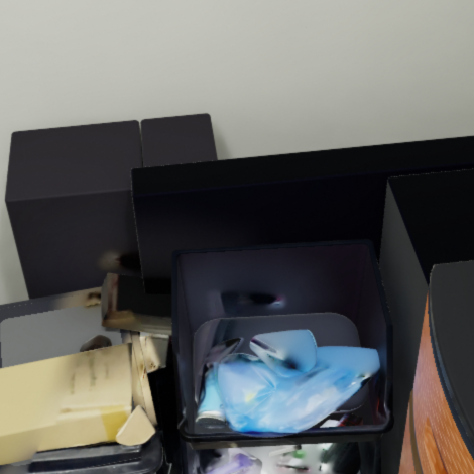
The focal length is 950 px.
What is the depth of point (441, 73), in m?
2.02
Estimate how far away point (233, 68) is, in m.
1.98
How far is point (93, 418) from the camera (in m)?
1.64
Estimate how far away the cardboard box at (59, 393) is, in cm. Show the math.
Real span ~ 16.9 cm
Edge pixels: (53, 358), (71, 449)
Apparent span = sqrt((71 - 53)**2 + (449 - 358)**2) = 93 px
Distance from the camera = focal length * real span / apparent span = 950 * 16.9 / 93 = 172.6 cm
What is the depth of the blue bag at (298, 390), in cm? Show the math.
Real span ~ 25.0 cm
Edge pixels: (220, 397), (363, 386)
Apparent span = sqrt((363 - 220)**2 + (397 - 386)**2) = 143 px
Distance from the camera = focal length * real span / apparent span = 950 * 25.0 / 143 = 166.1 cm
